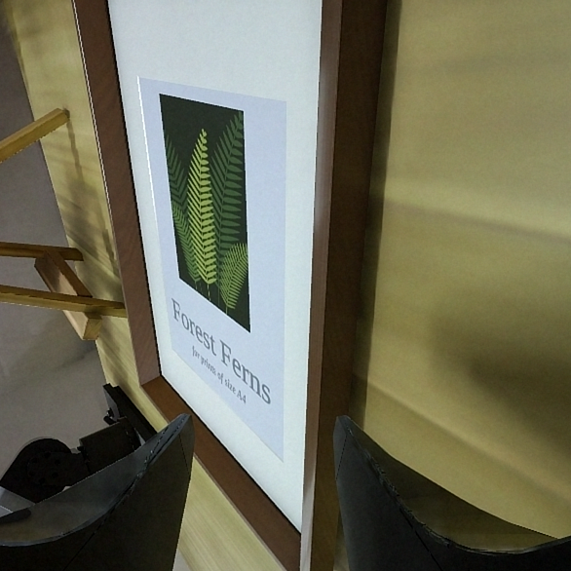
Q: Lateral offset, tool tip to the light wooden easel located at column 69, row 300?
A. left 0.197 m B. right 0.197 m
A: A
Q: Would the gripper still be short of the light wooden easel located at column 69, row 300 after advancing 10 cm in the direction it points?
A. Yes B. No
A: A
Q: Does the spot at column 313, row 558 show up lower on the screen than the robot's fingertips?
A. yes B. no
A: A
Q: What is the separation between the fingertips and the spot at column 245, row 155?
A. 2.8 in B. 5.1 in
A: B
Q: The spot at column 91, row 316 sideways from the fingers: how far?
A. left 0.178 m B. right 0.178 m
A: A
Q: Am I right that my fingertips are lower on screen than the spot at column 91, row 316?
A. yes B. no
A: A
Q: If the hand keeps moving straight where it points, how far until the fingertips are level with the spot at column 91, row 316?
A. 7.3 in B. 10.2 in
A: B
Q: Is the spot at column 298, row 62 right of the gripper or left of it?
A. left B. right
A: B
